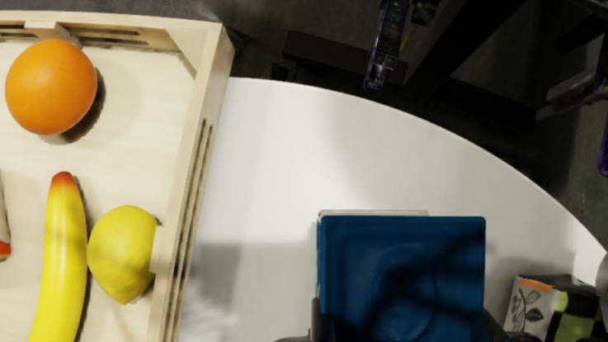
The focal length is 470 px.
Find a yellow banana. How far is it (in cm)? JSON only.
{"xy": [55, 282], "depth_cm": 30.1}
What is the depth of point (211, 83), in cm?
29.5
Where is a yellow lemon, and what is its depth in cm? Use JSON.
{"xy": [116, 234], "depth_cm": 28.1}
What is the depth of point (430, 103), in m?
1.071
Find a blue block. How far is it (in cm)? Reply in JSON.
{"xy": [434, 273], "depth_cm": 14.7}
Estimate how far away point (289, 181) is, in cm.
33.6
